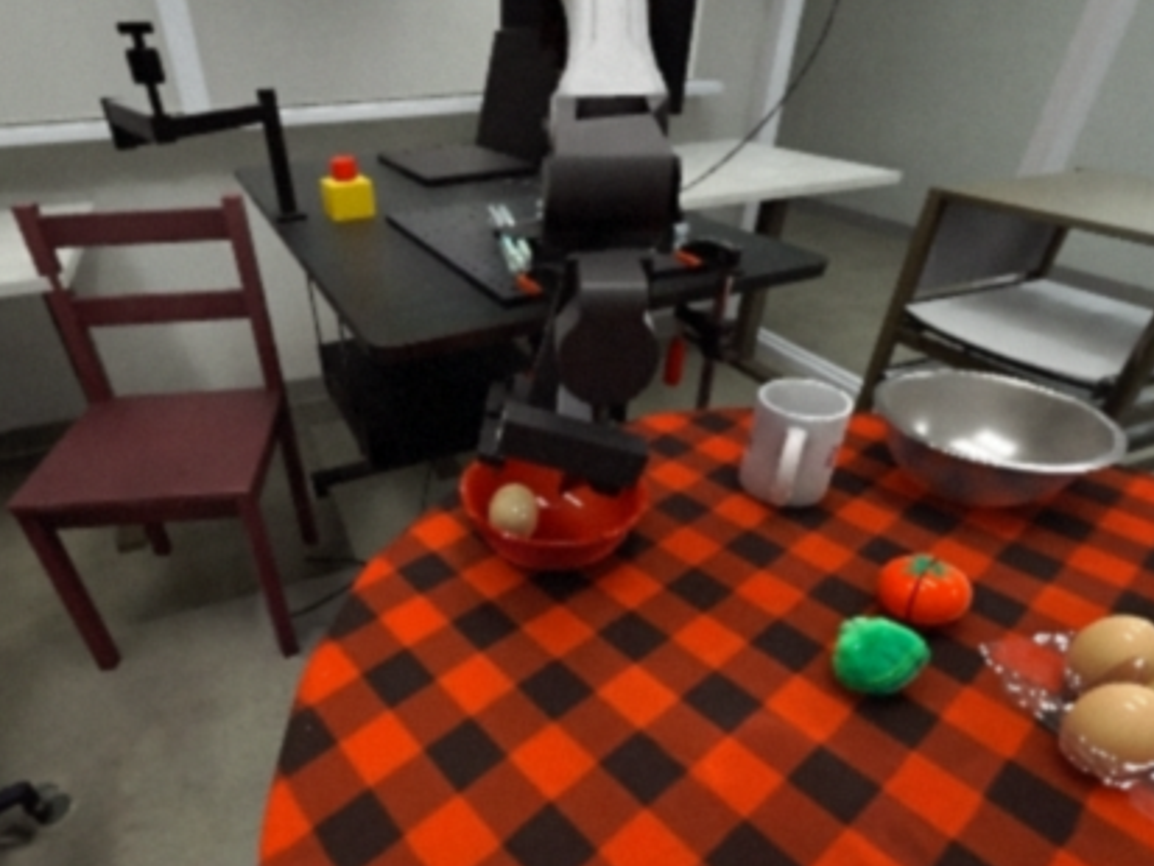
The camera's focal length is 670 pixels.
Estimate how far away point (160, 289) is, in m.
2.097
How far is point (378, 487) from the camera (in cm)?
200.5
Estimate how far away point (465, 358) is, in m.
1.561
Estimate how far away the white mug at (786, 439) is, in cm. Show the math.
True size ≈ 8.2 cm
Opposite edges: (749, 429), (838, 455)
Size in pixels = √((838 − 749)² + (455 − 429)²) = 93 px
Distance = focal length × true size ÷ size in pixels = 670 × 8.2 ÷ 93 = 59.1 cm
